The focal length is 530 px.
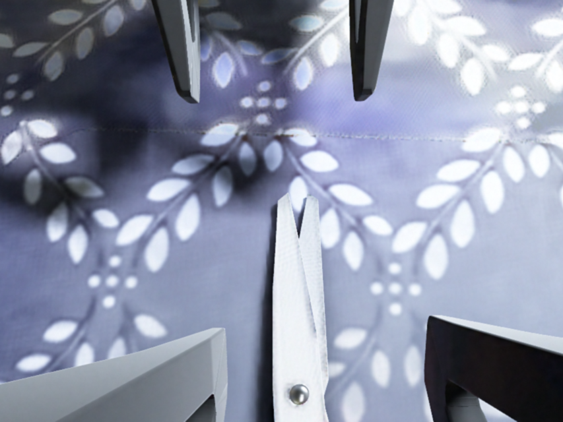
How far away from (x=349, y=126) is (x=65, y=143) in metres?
0.092

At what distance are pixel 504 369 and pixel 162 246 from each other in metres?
0.115

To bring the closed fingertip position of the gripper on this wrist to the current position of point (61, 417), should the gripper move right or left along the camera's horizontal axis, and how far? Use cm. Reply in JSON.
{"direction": "left", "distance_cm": 2.5}

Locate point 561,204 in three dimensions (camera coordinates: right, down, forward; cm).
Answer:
(8.6, -0.2, 16.0)

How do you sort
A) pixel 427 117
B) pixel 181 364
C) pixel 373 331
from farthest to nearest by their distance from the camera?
pixel 427 117
pixel 373 331
pixel 181 364

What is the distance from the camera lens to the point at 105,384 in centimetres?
5.3

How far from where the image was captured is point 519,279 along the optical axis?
6.04 inches

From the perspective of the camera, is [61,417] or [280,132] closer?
[61,417]

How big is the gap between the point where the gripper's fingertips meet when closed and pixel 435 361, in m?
0.022

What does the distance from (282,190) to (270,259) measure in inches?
0.88

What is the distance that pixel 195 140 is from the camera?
17.2 cm

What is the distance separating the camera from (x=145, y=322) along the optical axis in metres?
0.154

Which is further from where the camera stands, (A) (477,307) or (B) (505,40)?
(B) (505,40)

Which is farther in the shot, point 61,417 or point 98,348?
point 98,348

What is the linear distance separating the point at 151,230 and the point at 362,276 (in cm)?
6.5

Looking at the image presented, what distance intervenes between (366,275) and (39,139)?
113 millimetres

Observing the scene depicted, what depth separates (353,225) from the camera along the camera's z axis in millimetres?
161

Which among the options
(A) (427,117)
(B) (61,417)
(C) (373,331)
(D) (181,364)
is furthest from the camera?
(A) (427,117)

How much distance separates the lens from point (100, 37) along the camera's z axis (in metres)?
0.184

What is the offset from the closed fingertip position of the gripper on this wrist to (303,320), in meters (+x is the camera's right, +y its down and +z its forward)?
(-0.003, 0.002, 0.040)

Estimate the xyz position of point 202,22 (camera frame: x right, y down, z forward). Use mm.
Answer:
(-28, -66, 185)

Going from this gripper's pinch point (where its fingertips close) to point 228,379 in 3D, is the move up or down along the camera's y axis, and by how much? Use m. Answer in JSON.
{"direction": "down", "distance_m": 0.019}

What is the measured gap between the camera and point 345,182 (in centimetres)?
16.5

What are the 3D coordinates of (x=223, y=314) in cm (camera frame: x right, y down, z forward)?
(-1.7, 3.0, 15.4)

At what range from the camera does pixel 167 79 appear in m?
0.179

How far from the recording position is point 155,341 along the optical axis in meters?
0.152
